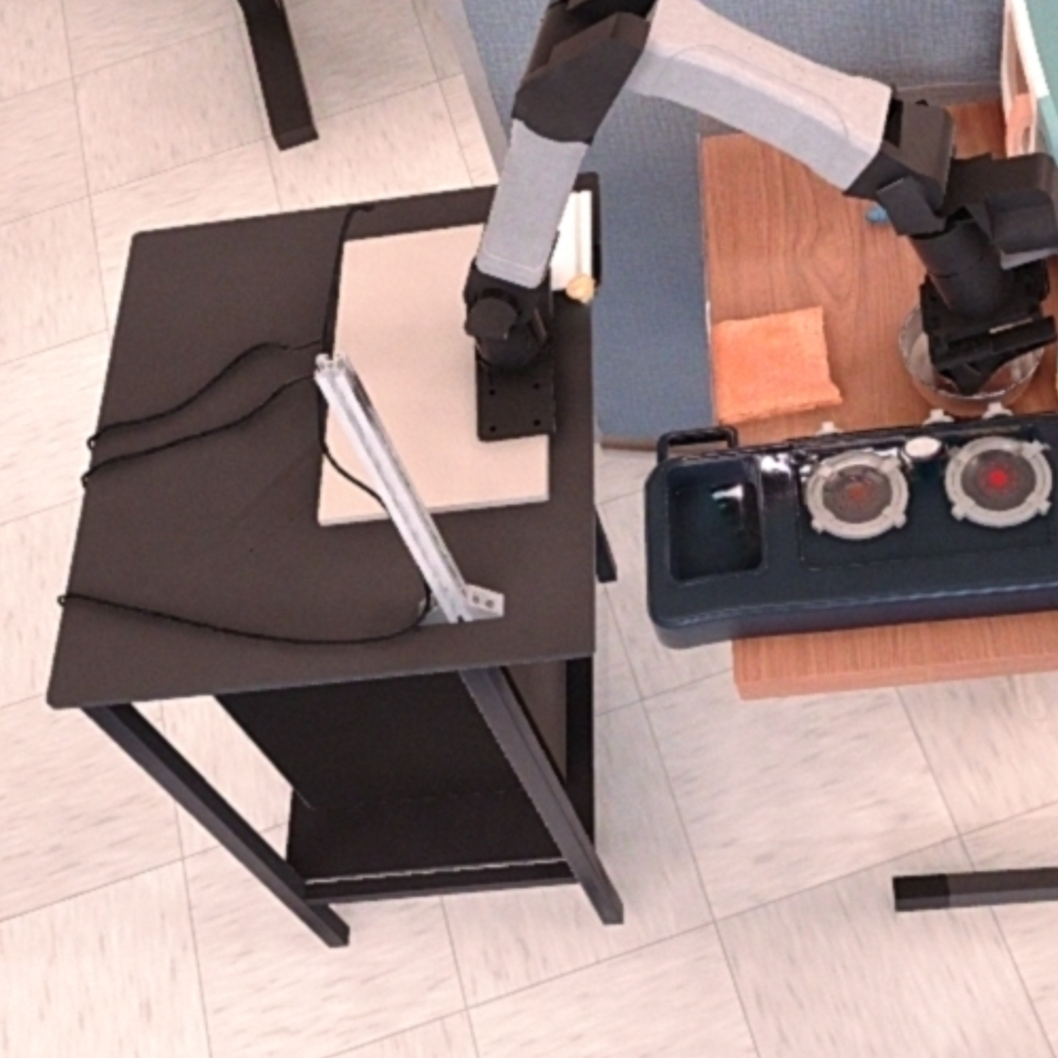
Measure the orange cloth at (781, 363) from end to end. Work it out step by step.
Physical span ~ 9.9 cm
Opposite edges: (714, 374), (826, 357)
Apparent span = sqrt((826 - 714)**2 + (374 - 357)**2) = 113 px
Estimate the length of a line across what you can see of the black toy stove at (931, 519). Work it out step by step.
Physical span ~ 16.5 cm
Opposite edges: (922, 424), (942, 620)
Apparent span = sqrt((942 - 922)**2 + (620 - 424)**2) = 197 px
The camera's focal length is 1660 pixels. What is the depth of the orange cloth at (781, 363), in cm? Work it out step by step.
Distance from the camera = focal length * physical span / apparent span = 1660 * 9.9 / 113 = 145.4 cm
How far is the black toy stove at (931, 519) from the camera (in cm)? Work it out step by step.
Distance from the camera = focal length * physical span / apparent span = 1660 * 16.5 / 197 = 139.0 cm
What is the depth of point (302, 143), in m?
2.749
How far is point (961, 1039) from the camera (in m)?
1.833
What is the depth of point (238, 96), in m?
2.841
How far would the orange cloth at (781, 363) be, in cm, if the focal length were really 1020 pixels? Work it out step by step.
Distance from the camera = focal length * physical span / apparent span = 1020 * 9.9 / 113 = 89.4 cm
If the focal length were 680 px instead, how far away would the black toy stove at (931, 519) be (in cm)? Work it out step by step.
Distance from the camera = focal length * physical span / apparent span = 680 * 16.5 / 197 = 57.0 cm
